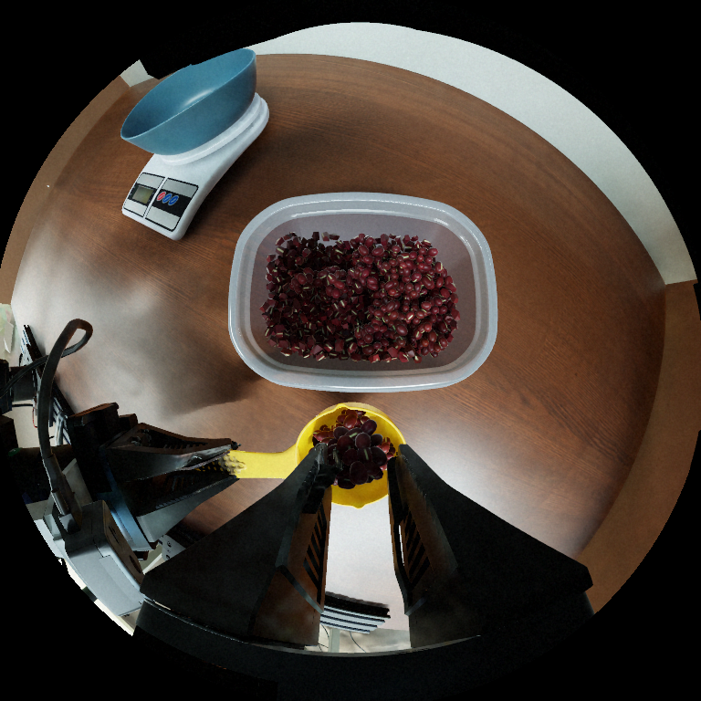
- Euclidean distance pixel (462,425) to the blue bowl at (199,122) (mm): 377
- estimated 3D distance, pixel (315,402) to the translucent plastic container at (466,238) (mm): 170
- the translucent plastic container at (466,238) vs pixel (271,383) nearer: translucent plastic container at (466,238)
